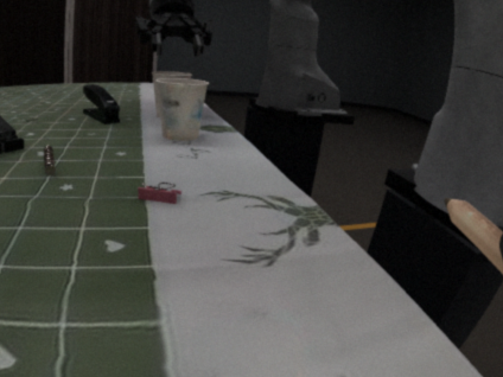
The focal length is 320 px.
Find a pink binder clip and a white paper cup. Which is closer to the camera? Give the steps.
Pink binder clip: pixel (172, 193), depth ≈ 26.3 cm
White paper cup: pixel (180, 115), depth ≈ 42.2 cm
Compare the depths: 26.3 < 42.2
Closer: pink binder clip
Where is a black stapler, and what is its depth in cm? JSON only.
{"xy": [106, 104], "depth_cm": 49.5}
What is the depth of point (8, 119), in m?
0.514
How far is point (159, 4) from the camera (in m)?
0.511
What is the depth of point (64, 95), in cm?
79.3
